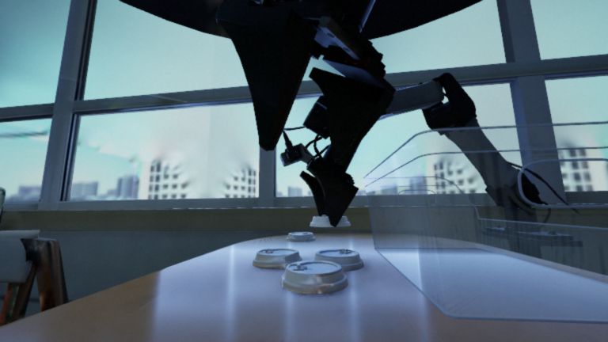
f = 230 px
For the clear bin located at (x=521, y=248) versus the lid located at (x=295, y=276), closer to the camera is the clear bin.
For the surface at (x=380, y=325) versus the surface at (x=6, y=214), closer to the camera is the surface at (x=380, y=325).
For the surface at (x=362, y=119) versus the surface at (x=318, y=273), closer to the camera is the surface at (x=362, y=119).
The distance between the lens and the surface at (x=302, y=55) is 14.1 cm.
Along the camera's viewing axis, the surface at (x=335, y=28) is 15.4 cm out.
